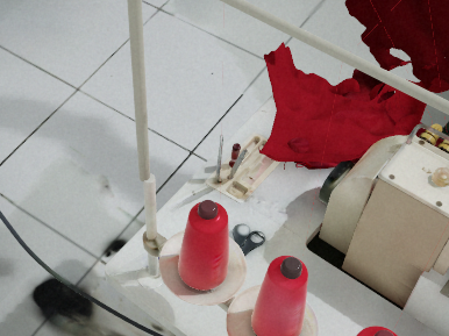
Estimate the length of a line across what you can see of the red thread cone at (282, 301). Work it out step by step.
True span ≈ 6.1 cm
Edges: (258, 294), (305, 308)
Span in the image = √((305 - 258)² + (308 - 294)²) = 49 px
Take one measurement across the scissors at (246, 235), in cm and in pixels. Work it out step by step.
True span ≈ 4.8 cm
Edges: (239, 224), (255, 247)
Span in the image = √((255 - 239)² + (247 - 224)²) = 28 px
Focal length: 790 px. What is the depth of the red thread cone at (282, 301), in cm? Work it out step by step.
Depth = focal length · true span / span in the image = 790 · 6.1 / 49 = 98.3 cm
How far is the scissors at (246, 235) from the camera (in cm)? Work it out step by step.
Depth = focal length · true span / span in the image = 790 · 4.8 / 28 = 135.4 cm
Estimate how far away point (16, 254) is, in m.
2.19
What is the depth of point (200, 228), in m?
0.99
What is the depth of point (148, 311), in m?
1.24
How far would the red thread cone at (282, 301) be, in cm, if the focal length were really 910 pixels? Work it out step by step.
Depth = focal length · true span / span in the image = 910 · 6.1 / 49 = 113.3 cm
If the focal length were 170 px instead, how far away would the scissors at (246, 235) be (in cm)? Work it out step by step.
Depth = focal length · true span / span in the image = 170 · 4.8 / 28 = 29.1 cm
